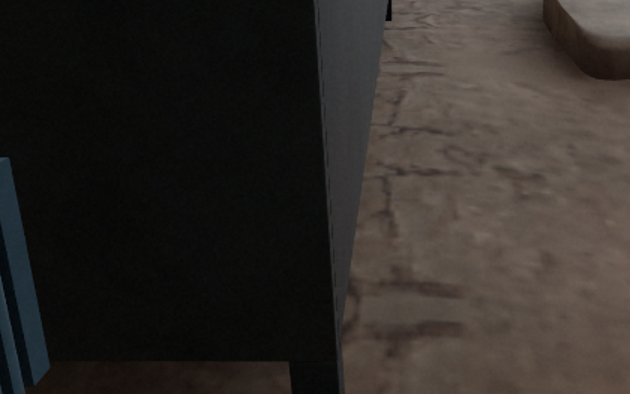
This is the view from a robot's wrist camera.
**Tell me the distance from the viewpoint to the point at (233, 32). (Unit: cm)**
52.6

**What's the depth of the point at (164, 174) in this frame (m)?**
0.579

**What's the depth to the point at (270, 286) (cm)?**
61.4

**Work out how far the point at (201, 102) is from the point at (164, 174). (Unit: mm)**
63

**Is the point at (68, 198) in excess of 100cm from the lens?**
no

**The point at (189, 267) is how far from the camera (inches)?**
24.2

